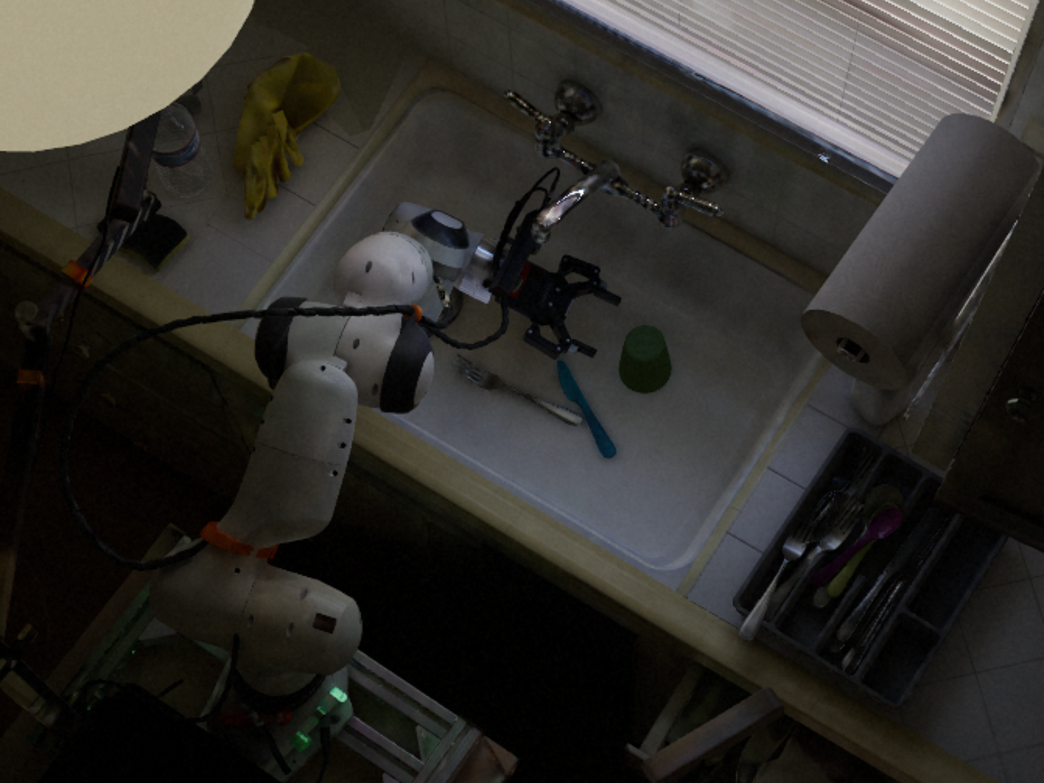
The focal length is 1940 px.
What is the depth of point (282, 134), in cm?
275.2
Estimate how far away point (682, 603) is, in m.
2.576
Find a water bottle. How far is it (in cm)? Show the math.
Location: (176, 158)
Edges: (154, 160), (200, 141)
Size in pixels = √((200 - 154)² + (160 - 141)²) = 50 px
Real size ≈ 6.9 cm
Depth = focal length · real size / size in pixels = 1940 · 6.9 / 50 = 267.7 cm
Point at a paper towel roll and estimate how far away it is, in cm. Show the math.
Location: (923, 232)
Edges: (840, 368), (1005, 129)
Size in pixels = √((1005 - 840)² + (368 - 129)²) = 290 px
Real size ≈ 30.8 cm
Depth = focal length · real size / size in pixels = 1940 · 30.8 / 290 = 206.0 cm
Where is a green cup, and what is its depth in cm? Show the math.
Location: (637, 361)
Edges: (621, 359), (670, 359)
Size in pixels = 670 - 621 = 49 px
Real size ≈ 7.3 cm
Depth = focal length · real size / size in pixels = 1940 · 7.3 / 49 = 289.0 cm
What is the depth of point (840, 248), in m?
2.648
